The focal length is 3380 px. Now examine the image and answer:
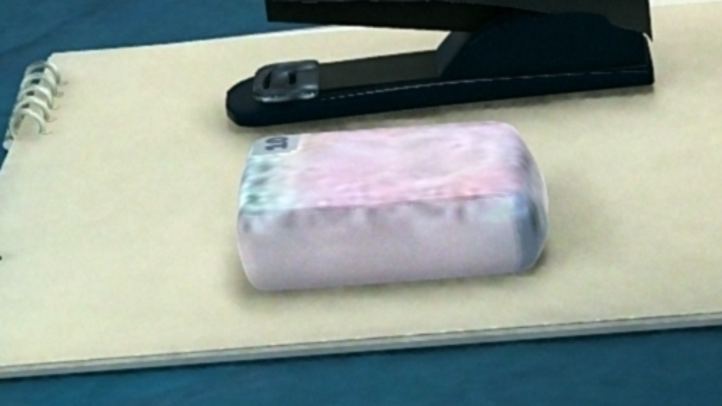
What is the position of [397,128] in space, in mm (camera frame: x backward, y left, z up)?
(-902, -10, 20)

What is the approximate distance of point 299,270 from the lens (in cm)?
86.5

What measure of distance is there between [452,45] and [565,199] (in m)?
0.09

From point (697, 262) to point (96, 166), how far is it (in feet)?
0.63

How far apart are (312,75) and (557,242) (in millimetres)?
128

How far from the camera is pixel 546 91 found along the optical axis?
96.3 centimetres

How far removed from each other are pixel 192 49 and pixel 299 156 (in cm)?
15.4

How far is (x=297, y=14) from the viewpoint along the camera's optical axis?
962 millimetres

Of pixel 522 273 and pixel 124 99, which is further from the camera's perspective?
pixel 124 99

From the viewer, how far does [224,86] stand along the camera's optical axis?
1.00 m

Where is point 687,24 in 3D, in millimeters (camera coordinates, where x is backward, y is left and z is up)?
(-1008, -98, 53)

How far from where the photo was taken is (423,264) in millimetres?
862

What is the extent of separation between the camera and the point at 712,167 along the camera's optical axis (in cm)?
91.0

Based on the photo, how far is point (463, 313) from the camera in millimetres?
845

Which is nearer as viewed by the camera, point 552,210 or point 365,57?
point 552,210

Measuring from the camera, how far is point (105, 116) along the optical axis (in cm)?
99.4

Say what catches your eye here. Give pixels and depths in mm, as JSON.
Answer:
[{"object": "black stapler", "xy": [591, 4], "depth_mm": 955}]
